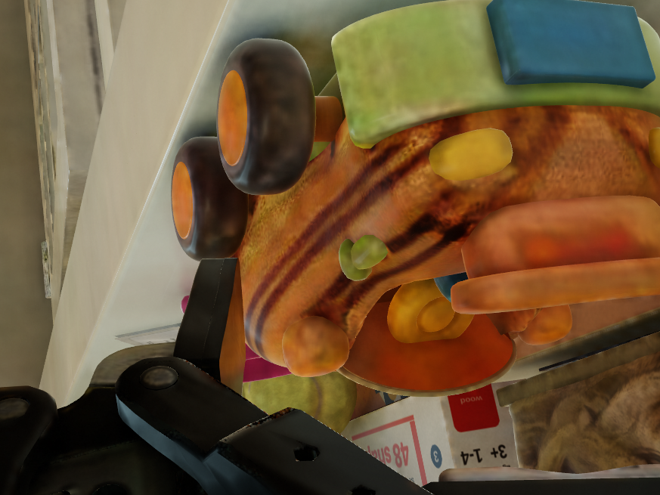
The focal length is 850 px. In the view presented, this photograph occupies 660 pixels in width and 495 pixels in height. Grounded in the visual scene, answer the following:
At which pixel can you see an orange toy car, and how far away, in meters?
(410, 287), 0.189 meters

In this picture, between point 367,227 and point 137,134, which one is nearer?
point 367,227

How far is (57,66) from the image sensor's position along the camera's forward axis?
1.648 feet

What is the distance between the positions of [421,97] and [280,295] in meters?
0.062

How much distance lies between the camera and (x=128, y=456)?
11.0 centimetres

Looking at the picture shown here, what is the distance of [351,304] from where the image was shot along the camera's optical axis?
0.176m

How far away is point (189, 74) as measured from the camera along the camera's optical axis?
7.24 inches

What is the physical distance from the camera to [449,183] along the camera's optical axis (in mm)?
142

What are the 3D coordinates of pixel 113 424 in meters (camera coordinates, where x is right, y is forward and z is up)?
(-0.029, 0.113, -0.023)

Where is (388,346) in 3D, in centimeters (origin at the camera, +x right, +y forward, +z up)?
(1.3, 19.4, -2.2)

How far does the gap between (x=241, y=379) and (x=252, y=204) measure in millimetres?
55

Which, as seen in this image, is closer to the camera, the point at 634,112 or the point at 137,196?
the point at 634,112

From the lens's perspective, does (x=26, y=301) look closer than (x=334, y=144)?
No

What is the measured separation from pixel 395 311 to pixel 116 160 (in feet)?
0.442

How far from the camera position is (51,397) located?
110 mm

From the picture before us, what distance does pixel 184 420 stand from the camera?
10.3 cm

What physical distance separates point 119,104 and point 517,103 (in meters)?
0.164

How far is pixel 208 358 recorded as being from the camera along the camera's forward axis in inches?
4.79
